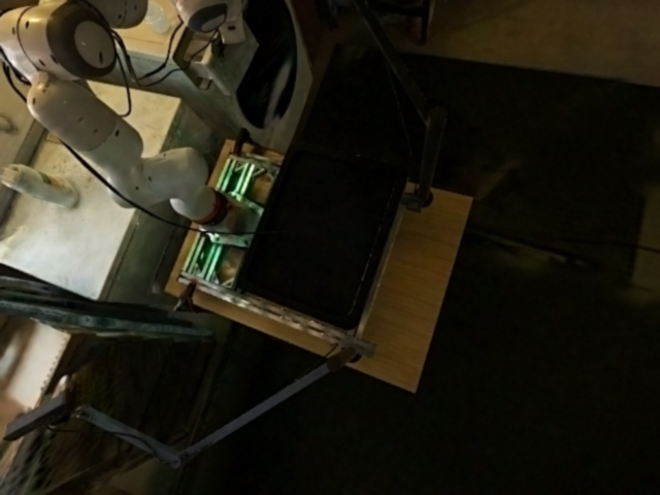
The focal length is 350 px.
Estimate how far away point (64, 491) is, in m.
1.238
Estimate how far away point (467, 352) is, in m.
1.723
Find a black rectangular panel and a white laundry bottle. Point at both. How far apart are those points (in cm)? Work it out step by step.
Black rectangular panel: at (334, 253), depth ≈ 94.9 cm
White laundry bottle: at (38, 184), depth ≈ 108.4 cm
Difference in the image plane ≈ 94.8 cm
Depth difference = 108.4 − 94.9 = 13.5 cm
Total distance = √(difference in the image plane² + depth difference²) = √(94.8² + 13.5²) = 95.8 cm
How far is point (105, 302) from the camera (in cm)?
147.6
